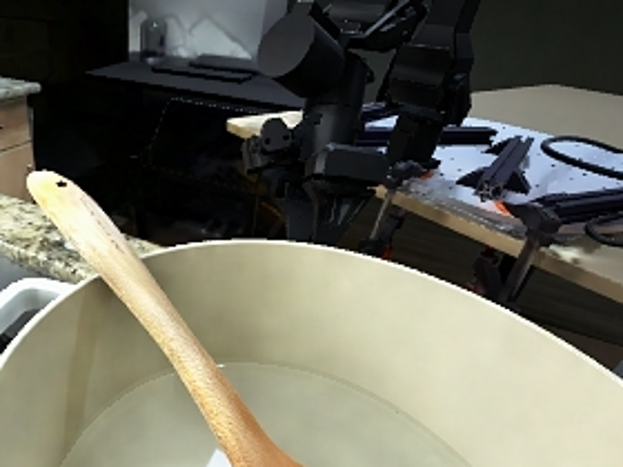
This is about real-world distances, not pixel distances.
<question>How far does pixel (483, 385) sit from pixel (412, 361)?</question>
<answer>33 mm.</answer>
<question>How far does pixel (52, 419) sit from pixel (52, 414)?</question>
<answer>2 mm.</answer>
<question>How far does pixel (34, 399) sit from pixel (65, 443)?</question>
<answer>47 mm.</answer>
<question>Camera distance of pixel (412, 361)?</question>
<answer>273 mm.</answer>
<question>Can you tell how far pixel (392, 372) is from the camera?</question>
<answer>279 mm.</answer>
